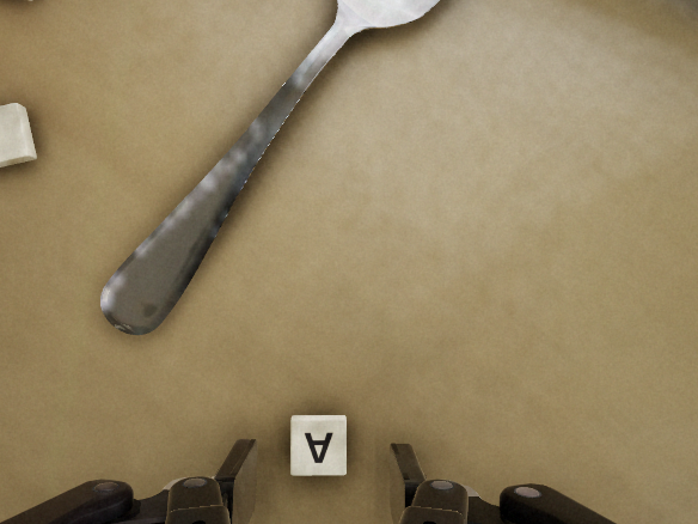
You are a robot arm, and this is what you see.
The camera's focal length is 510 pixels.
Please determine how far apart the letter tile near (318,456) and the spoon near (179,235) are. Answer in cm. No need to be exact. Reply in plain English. The letter tile near (318,456) and the spoon near (179,235) sit about 9 cm from each other.
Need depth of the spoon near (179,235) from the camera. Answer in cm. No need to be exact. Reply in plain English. From where the picture was taken, the spoon near (179,235) is about 17 cm away.
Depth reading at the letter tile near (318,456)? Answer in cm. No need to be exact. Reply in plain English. In camera coordinates, the letter tile near (318,456) has a depth of 17 cm.
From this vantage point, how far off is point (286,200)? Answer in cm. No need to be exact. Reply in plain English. The depth of point (286,200) is 18 cm.
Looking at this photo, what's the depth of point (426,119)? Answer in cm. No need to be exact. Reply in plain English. Point (426,119) sits 18 cm from the camera.
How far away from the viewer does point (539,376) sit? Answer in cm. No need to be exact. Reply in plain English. From where the picture was taken, point (539,376) is about 18 cm away.
